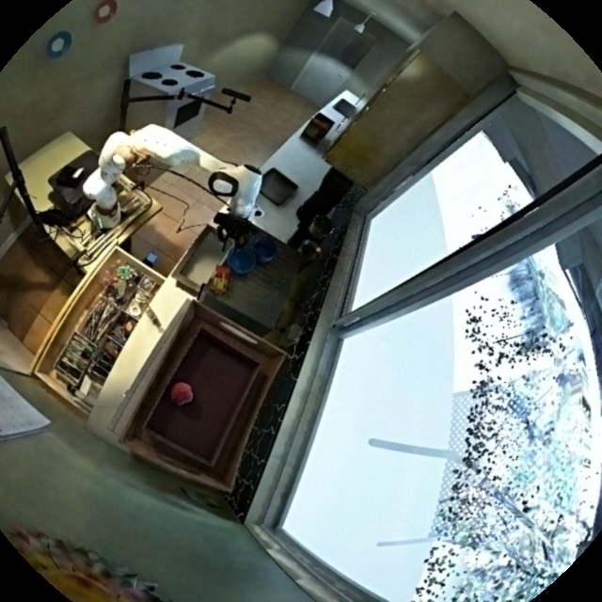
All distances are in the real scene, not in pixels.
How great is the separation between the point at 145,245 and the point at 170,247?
0.240 meters

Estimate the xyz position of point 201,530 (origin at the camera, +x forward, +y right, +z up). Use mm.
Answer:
(450, -255, -588)

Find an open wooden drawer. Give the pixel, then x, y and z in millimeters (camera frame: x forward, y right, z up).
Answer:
(54, 345), at (808, -1143, -207)

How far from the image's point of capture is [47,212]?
923 mm

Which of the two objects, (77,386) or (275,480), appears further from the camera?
(77,386)

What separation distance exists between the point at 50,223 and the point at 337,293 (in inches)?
63.88

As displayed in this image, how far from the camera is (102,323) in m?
1.019

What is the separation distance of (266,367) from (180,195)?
2255 mm

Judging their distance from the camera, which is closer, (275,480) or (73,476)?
(73,476)

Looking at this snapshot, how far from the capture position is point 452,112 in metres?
0.846

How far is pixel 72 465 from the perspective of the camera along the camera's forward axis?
0.378 meters

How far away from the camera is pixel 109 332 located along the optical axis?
1041mm

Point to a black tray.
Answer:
(280, 184)

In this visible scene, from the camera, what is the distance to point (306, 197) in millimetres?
1787

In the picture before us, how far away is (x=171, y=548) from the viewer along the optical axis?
11.69 inches

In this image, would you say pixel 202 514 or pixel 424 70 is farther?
pixel 424 70

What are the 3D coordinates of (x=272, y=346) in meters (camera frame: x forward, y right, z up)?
(0.853, -0.095, -0.151)

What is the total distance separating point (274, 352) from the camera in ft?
2.853

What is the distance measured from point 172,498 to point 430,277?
3.357ft
